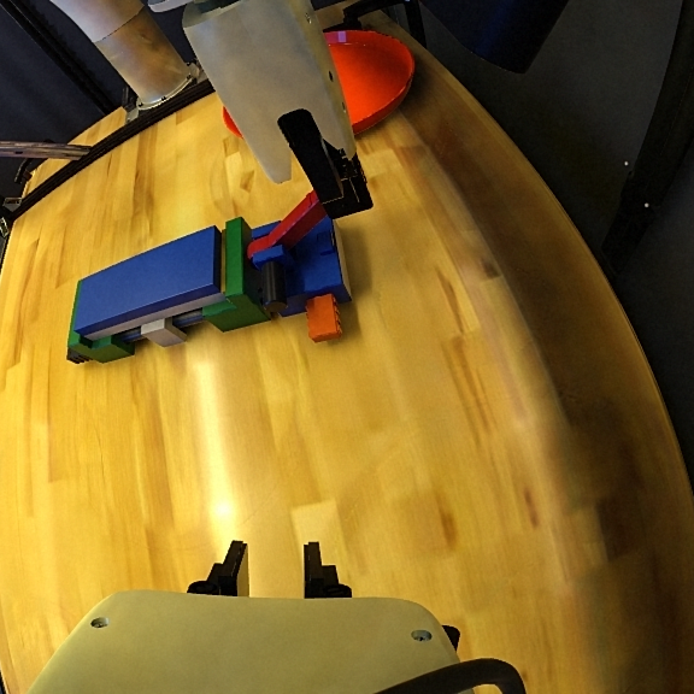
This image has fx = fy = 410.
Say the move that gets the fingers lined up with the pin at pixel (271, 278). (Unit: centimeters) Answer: 0.9 centimeters left; 16.4 centimeters up
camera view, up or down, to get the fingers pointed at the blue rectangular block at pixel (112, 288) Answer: up
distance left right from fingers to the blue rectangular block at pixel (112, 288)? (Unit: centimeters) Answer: 16.0 centimeters left
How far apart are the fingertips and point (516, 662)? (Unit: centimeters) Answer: ~19.6 centimeters
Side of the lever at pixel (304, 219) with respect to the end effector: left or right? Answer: right
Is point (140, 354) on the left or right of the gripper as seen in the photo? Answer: left
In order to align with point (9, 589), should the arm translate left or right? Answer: left
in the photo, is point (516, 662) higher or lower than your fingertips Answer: lower
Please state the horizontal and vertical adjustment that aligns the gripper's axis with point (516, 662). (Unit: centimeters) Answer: 16.0 centimeters right; 10.9 centimeters down
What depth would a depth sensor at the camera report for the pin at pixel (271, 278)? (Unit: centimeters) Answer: ~29.9 centimeters
